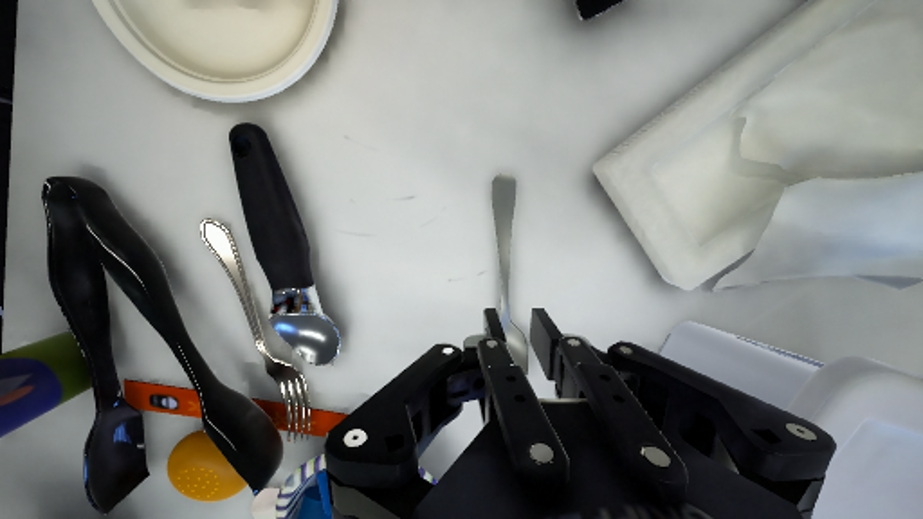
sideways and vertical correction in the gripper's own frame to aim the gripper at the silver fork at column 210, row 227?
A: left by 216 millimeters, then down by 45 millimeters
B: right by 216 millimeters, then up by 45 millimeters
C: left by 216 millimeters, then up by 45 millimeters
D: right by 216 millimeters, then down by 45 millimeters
C

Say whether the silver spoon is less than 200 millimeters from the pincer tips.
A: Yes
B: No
A

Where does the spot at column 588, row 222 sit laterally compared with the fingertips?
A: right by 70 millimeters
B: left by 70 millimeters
A

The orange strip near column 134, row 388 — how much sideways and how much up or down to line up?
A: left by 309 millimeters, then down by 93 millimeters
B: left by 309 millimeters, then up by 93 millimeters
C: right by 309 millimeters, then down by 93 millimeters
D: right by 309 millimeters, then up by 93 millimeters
A

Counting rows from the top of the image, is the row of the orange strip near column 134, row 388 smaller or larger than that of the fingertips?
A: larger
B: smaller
A

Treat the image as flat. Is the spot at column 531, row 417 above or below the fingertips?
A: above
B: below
B

